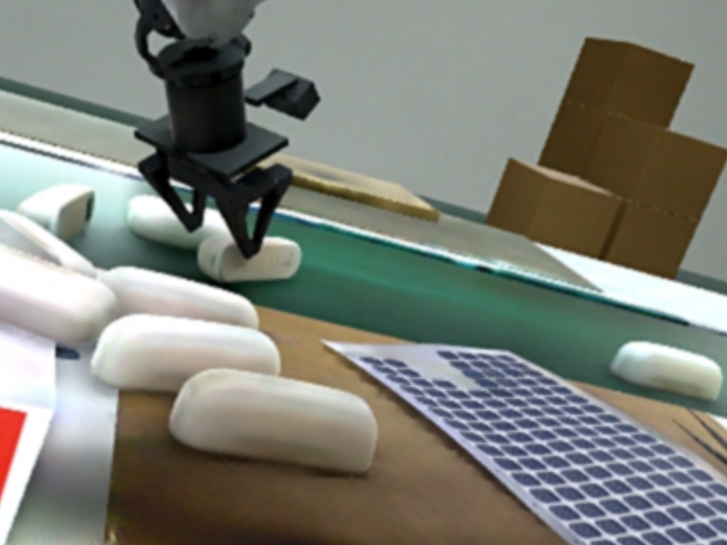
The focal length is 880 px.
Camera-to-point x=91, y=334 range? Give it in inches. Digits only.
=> 19.2
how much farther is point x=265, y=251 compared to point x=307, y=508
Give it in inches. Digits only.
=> 12.9
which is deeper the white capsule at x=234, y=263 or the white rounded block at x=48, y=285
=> white capsule
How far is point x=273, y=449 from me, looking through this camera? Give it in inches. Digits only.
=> 17.2
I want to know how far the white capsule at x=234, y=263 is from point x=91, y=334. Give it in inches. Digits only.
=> 9.2
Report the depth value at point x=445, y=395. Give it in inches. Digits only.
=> 24.3
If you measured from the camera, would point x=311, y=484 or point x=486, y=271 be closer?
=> point x=311, y=484
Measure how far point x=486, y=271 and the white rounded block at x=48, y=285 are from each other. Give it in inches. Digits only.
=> 27.7
